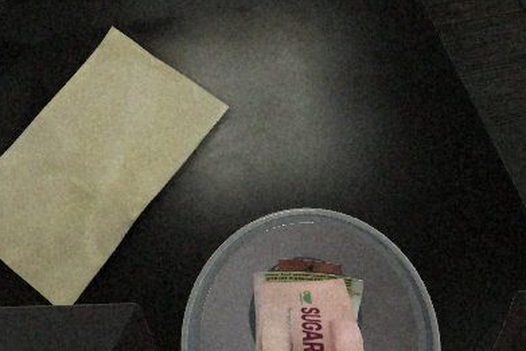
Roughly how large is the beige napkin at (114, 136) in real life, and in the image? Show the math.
Physical size: about 16.4 cm
Edge pixels: (6, 263), (173, 68)
Size in pixels = sqrt((173 - 6)^2 + (263 - 68)^2) = 257 px
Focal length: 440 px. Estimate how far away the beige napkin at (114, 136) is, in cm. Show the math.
Distance from the camera = focal length * physical size / size in pixels = 440 * 16.4 / 257 = 28.1 cm
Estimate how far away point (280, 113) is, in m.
0.30
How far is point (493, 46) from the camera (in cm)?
141.1
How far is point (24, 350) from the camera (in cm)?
4.3
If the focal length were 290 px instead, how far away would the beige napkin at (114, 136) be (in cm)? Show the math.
Distance from the camera = focal length * physical size / size in pixels = 290 * 16.4 / 257 = 18.5 cm
